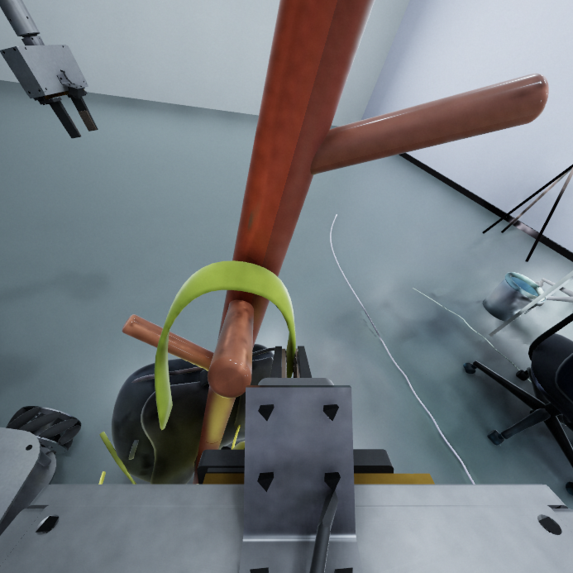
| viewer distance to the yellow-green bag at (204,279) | 6 inches. |
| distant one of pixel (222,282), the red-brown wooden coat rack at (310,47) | Pixel (222,282). |
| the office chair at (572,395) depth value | 44 inches. |
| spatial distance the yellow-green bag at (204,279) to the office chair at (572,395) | 63 inches. |
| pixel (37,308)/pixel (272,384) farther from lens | Pixel (37,308). |
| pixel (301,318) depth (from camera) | 63 inches. |
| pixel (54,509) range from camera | 3 inches. |
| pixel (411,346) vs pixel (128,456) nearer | Pixel (128,456). |
